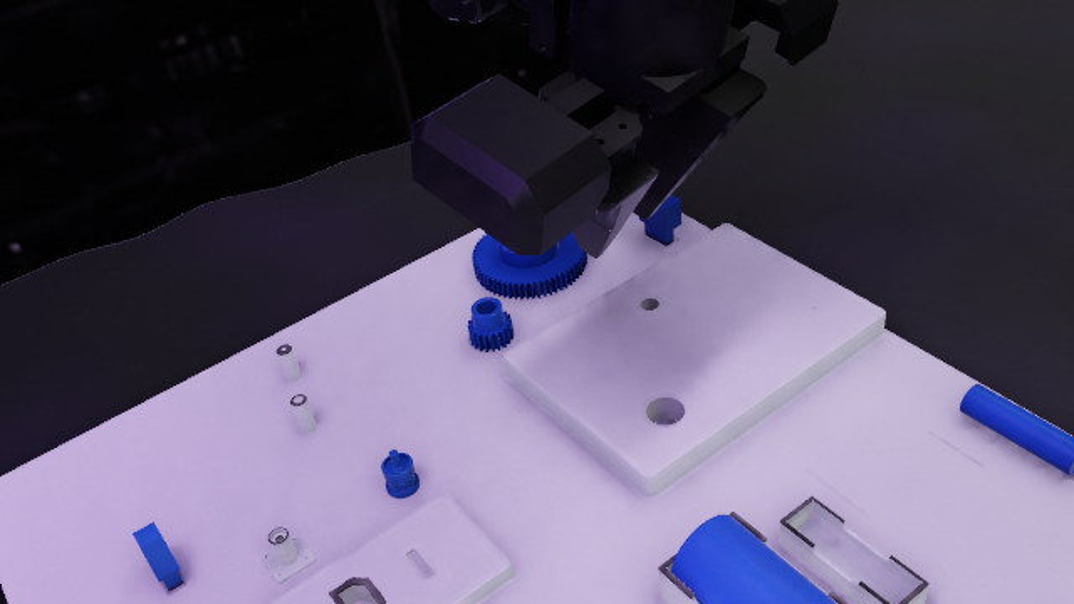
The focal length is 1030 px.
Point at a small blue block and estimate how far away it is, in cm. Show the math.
Position in the image: (173, 579)
Edge pixels: (142, 526), (176, 586)
Apparent span = sqrt((176 - 142)^2 + (586 - 526)^2) = 69 px
Real span: about 2.9 cm
Distance from the camera = focal length * real span / apparent span = 1030 * 2.9 / 69 = 43.3 cm
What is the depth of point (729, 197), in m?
0.602
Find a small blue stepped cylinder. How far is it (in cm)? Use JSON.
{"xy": [398, 482], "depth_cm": 43.8}
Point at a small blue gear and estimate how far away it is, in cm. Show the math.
Position in the image: (482, 324)
Edge pixels: (490, 297), (490, 348)
Apparent span = 348 - 297 = 51 px
Real span: about 2.5 cm
Distance from the camera = focal length * real span / apparent span = 1030 * 2.5 / 51 = 50.5 cm
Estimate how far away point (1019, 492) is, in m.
0.408
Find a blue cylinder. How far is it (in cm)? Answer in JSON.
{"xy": [980, 398], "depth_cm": 43.1}
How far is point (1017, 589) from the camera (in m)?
0.375
